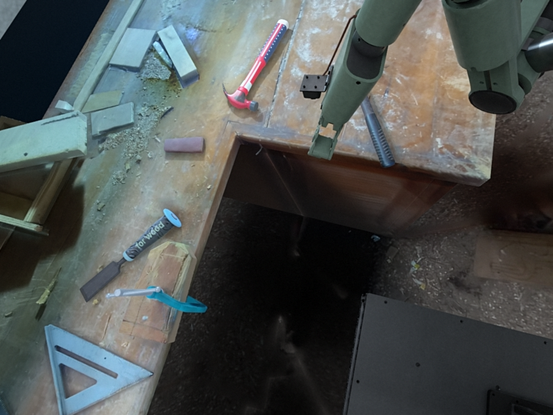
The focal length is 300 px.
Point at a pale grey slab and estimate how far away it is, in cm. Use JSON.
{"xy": [138, 49], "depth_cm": 85.5}
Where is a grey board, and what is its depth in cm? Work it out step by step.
Position in the image: (116, 121)
Endpoints: (91, 125), (133, 113)
Span in the image = √((133 - 91)² + (125 - 113)²) = 44 px
Actual span ≈ 11.7 cm
Depth = focal length · actual span / span in the image = 300 · 11.7 / 44 = 79.8 cm
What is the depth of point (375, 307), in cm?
97.7
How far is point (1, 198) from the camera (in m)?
0.699
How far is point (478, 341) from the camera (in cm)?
91.1
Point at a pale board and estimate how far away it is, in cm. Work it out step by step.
Position in the image: (25, 140)
Endpoints: (38, 121), (47, 162)
Span in the image = √((47 - 38)² + (162 - 121)²) = 42 px
Actual span ≈ 9.9 cm
Depth = focal length · actual span / span in the image = 300 · 9.9 / 42 = 70.7 cm
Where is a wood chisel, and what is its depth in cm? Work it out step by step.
Position in the image: (86, 290)
Endpoints: (80, 292), (175, 215)
Span in the image = √((175 - 80)² + (292 - 215)²) = 122 px
Actual span ≈ 27.0 cm
Depth = focal length · actual span / span in the image = 300 · 27.0 / 122 = 66.4 cm
